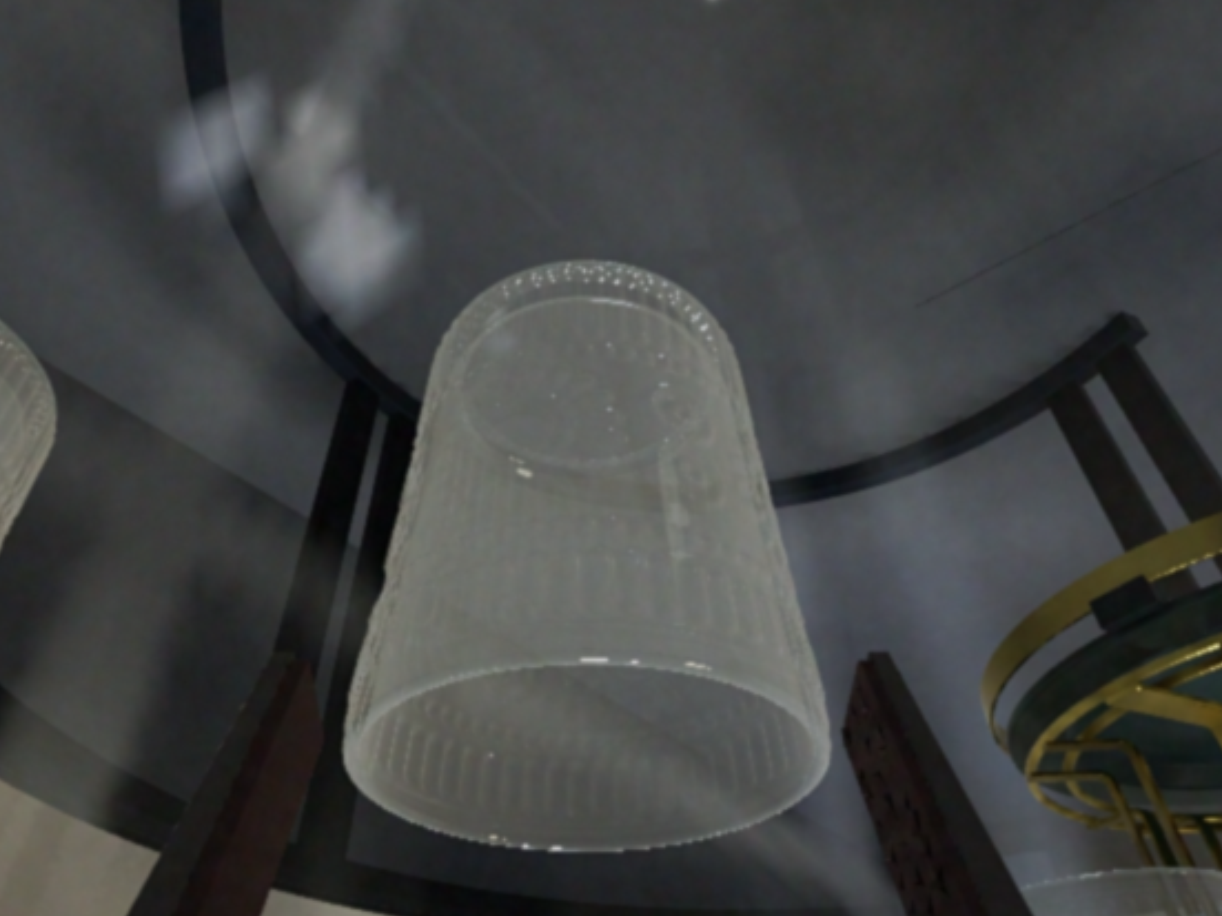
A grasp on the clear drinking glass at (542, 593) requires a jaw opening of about 0.067 meters.
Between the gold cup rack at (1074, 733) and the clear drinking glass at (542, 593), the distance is 0.289 meters.
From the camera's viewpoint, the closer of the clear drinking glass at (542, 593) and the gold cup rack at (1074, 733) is the clear drinking glass.
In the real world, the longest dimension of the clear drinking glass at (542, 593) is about 0.117 meters.
